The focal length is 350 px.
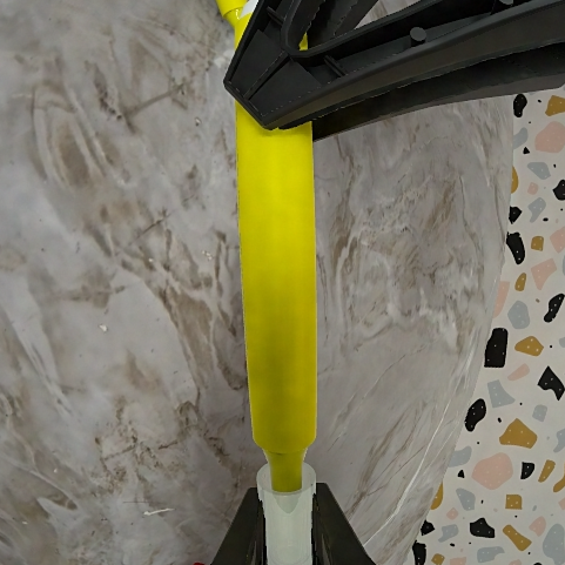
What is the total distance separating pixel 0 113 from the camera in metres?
0.099

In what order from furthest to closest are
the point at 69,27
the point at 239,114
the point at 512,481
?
the point at 512,481 → the point at 69,27 → the point at 239,114

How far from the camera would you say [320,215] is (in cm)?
20.3

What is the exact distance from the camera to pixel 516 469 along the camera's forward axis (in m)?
0.359

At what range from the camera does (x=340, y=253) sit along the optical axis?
21.6 cm

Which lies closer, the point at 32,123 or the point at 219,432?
the point at 32,123

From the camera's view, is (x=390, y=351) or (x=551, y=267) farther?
(x=551, y=267)

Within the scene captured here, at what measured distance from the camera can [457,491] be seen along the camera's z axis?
413mm

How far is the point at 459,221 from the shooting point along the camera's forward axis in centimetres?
31.2

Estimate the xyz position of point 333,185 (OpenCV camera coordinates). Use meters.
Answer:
(0.030, -0.059, 0.206)

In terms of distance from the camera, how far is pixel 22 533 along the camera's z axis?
0.369 ft

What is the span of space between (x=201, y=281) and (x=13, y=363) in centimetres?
9.5

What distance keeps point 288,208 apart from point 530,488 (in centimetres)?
51.6

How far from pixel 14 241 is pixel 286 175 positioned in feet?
0.388

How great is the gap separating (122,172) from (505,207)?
449mm

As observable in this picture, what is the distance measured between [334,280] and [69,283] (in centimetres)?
14.9

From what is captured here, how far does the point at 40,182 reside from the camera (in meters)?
0.115

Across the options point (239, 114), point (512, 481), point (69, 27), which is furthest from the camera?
point (512, 481)

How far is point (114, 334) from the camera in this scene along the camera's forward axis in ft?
0.464

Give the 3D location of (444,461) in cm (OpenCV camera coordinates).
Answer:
(20.9, 22.8, 38.0)

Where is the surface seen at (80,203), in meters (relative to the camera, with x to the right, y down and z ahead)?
(-0.083, -0.033, 0.127)

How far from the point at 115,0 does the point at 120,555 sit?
11.48 inches

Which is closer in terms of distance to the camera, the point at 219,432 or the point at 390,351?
the point at 219,432
